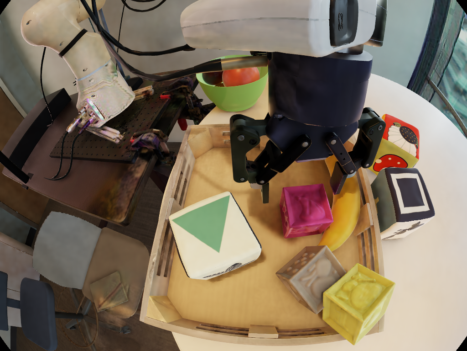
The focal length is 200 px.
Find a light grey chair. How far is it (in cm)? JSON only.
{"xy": [77, 252], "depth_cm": 79.1}
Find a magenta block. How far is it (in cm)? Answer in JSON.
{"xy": [314, 214], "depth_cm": 21.0}
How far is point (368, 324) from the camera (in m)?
0.11
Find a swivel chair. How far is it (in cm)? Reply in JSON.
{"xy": [45, 290], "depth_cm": 57.6}
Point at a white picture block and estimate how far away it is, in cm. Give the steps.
Position in the image: (208, 231)
Endpoints: (177, 252), (248, 222)
Apparent size = sqrt((248 - 177)**2 + (252 - 222)**2) = 77 px
Actual size ~ 7.7 cm
Depth = focal length * actual size / apparent size = 200 * 7.7 / 77 = 20.0 cm
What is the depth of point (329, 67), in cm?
8.3
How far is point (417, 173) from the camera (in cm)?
18.7
